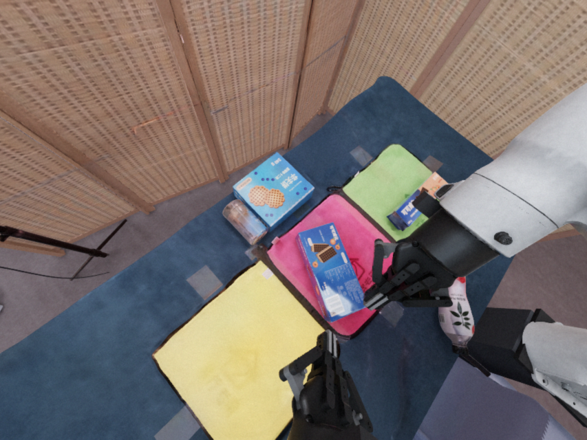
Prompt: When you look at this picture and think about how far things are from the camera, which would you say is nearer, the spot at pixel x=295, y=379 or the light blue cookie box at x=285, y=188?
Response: The spot at pixel x=295, y=379

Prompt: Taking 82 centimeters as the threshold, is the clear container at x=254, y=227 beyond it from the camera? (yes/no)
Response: No

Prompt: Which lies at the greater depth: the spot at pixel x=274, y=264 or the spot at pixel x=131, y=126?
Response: The spot at pixel x=131, y=126

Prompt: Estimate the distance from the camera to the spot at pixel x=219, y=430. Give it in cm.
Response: 40.9 centimeters

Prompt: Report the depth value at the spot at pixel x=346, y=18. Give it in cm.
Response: 107.0 centimeters

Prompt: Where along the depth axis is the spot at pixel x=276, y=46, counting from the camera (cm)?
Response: 82.3 centimeters

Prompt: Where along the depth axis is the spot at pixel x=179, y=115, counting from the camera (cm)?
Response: 81.3 centimeters

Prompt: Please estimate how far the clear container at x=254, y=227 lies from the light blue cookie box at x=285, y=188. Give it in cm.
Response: 13.7 centimeters

